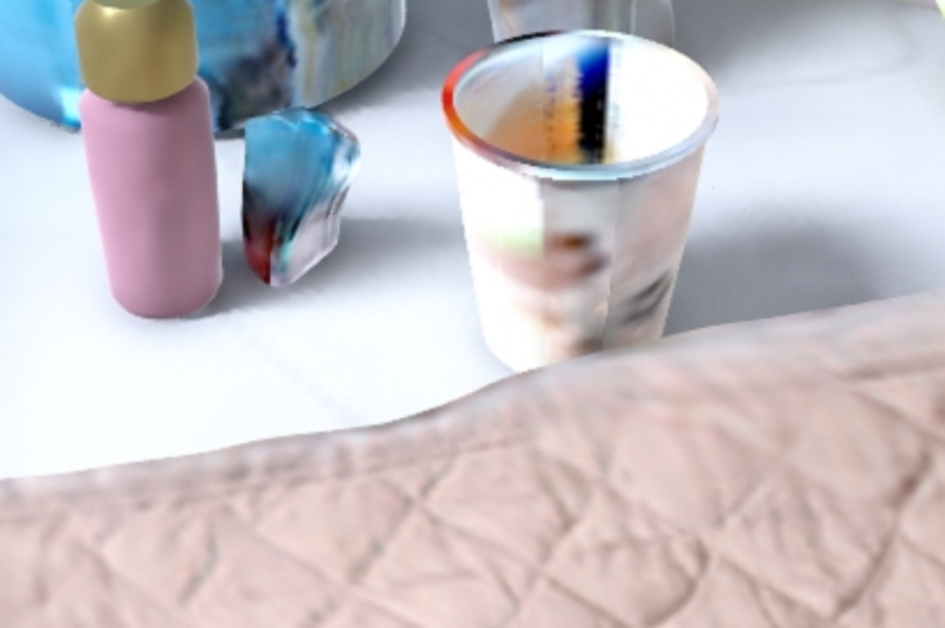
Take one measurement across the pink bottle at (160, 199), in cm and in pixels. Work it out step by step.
True size ≈ 3.6 cm
Edges: (94, 207), (216, 194)
Size in the image = √((216 - 94)² + (207 - 194)²) = 123 px
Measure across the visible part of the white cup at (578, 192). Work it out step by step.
True size ≈ 6.5 cm
Edges: (462, 214), (700, 170)
Size in the image = √((700 - 462)² + (214 - 170)²) = 242 px
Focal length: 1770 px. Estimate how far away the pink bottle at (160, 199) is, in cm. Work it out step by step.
Depth = focal length × true size / size in the image = 1770 × 3.6 / 123 = 51.8 cm
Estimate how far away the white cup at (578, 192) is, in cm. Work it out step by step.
Depth = focal length × true size / size in the image = 1770 × 6.5 / 242 = 47.5 cm
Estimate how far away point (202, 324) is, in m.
0.538
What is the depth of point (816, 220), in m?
0.559
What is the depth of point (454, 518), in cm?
44.1
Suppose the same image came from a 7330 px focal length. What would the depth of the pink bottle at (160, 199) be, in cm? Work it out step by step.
Depth = focal length × true size / size in the image = 7330 × 3.6 / 123 = 214.5 cm
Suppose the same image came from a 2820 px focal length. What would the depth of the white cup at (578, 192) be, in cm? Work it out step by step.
Depth = focal length × true size / size in the image = 2820 × 6.5 / 242 = 75.7 cm
